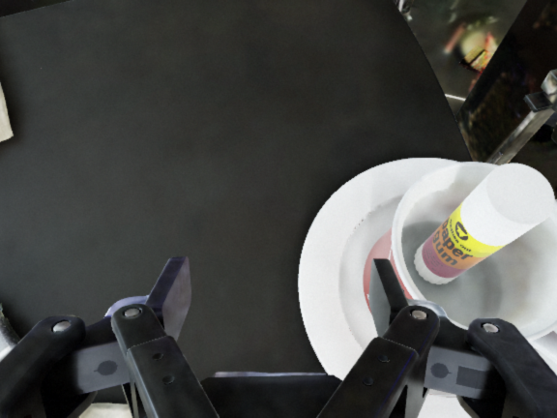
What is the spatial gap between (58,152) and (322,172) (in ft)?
0.688

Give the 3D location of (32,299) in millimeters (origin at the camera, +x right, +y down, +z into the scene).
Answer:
(-170, 62, 303)

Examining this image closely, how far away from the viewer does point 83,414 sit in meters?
0.269

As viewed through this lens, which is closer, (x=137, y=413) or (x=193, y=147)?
(x=137, y=413)

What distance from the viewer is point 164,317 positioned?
14.3 cm

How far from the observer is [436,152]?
1.119ft

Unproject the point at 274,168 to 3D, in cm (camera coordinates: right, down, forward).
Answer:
(-0.3, -3.1, 33.8)

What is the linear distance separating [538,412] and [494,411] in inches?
1.27

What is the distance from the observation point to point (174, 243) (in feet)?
1.038

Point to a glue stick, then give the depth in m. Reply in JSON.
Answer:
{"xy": [440, 249], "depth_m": 0.248}

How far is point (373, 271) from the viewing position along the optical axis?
16.8 cm

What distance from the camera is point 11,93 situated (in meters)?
0.370

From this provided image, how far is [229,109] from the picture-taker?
0.360 m

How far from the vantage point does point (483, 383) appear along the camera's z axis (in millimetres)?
123

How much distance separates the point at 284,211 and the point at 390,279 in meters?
0.175

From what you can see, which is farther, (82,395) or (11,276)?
(11,276)

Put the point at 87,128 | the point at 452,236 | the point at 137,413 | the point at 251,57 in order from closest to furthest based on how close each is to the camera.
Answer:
the point at 137,413 < the point at 452,236 < the point at 87,128 < the point at 251,57
